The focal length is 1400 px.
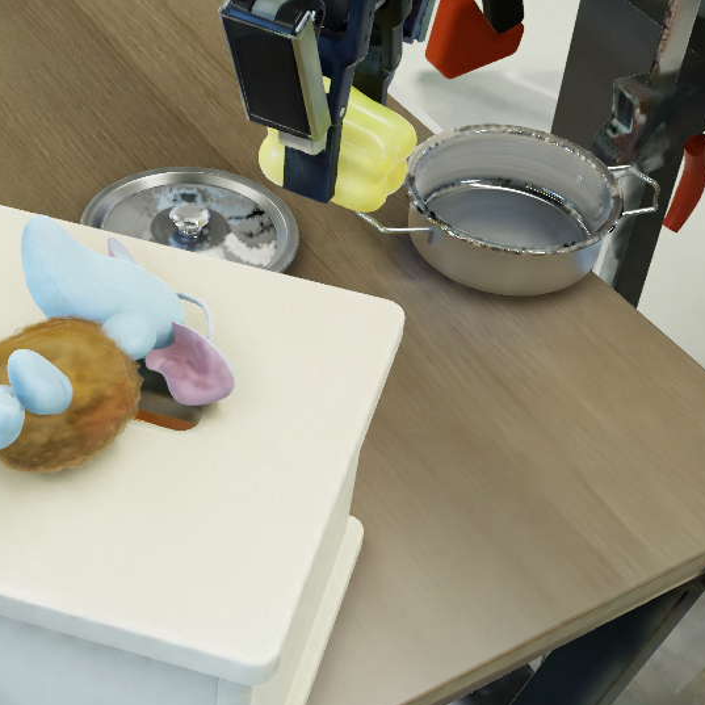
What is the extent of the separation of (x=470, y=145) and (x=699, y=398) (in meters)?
0.170

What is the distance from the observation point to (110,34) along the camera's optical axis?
76.3 centimetres

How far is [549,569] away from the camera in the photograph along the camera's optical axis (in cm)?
51.0

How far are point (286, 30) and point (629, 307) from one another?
225mm

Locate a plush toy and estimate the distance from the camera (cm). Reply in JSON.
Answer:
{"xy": [78, 351], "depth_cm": 35.3}

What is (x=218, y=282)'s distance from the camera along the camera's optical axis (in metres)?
0.439

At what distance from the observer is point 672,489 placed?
0.547 meters

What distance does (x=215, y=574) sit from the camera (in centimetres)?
35.0

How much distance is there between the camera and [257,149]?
0.695 m

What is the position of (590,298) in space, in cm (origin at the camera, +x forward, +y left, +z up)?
(63.1, -10.6, 2.4)

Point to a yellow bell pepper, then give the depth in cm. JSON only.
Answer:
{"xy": [385, 149], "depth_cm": 56.2}

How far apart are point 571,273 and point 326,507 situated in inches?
11.17

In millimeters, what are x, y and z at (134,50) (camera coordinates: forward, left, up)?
(753, 116, 160)

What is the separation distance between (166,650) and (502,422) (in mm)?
257

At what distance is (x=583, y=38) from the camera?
2.880 feet

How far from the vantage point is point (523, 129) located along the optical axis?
67.3 cm

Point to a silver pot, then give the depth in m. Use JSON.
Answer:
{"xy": [475, 185], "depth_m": 0.686}
